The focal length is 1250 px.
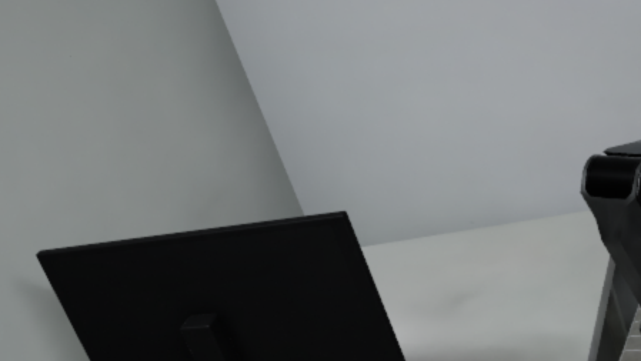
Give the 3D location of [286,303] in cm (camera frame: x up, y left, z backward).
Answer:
(-17.1, 4.7, -175.9)

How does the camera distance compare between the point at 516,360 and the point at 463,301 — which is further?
the point at 463,301

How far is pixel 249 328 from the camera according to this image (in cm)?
180.9

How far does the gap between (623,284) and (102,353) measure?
1116 millimetres

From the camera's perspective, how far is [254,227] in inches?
68.22

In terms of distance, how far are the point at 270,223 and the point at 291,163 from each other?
1.038 m

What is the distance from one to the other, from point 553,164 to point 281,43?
24.22 inches

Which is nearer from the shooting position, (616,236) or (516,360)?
(616,236)

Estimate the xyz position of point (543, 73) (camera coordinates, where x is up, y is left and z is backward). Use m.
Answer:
(0.206, -0.428, -2.374)

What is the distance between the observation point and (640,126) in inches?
92.23

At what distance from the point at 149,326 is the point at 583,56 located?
974 millimetres

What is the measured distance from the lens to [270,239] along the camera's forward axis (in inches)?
68.04

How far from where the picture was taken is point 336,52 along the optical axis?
2554 mm

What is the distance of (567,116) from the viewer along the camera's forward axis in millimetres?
2399

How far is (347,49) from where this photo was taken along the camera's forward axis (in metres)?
2.538

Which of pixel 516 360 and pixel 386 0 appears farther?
pixel 386 0

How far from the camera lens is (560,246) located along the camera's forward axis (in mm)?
2400
